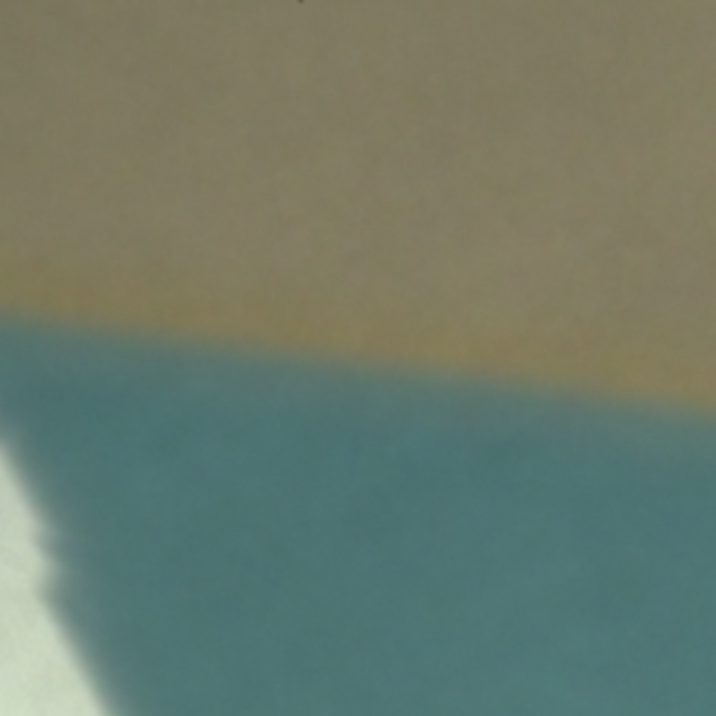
The 3D distance between the spot at pixel column 406, row 137 and the spot at pixel column 257, row 295 comes to 23 mm.
In this image, the depth of the spot at pixel column 651, row 134 is roughly 566 mm.
Seen from the camera, the spot at pixel column 82, row 578 lies at a depth of 541 mm.
The segment joining the spot at pixel column 575, row 6 and the spot at pixel column 82, row 578 has a length of 81 mm.
The z-distance from the camera to the spot at pixel column 411, row 535 is 543 mm.
The spot at pixel column 257, row 295 has a depth from the camera of 557 mm.
Seen from the camera, the spot at pixel column 406, row 137 lies at a depth of 566 mm.
